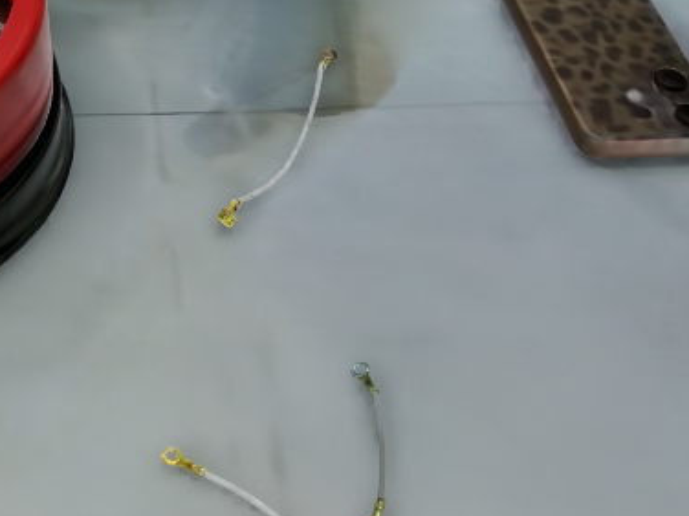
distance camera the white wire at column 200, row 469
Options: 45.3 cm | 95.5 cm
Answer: 45.3 cm
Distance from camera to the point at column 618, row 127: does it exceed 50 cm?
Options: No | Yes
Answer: Yes
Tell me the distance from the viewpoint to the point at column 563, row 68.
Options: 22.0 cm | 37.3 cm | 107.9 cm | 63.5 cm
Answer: 63.5 cm
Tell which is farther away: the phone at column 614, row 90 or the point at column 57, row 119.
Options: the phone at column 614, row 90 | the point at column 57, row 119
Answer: the phone at column 614, row 90
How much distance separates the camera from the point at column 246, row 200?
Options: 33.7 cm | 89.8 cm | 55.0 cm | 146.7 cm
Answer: 55.0 cm
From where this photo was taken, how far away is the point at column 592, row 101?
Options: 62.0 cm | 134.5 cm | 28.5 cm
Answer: 62.0 cm
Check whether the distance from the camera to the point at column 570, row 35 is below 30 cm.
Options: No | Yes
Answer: No
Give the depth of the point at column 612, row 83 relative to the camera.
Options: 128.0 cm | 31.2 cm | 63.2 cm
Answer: 63.2 cm
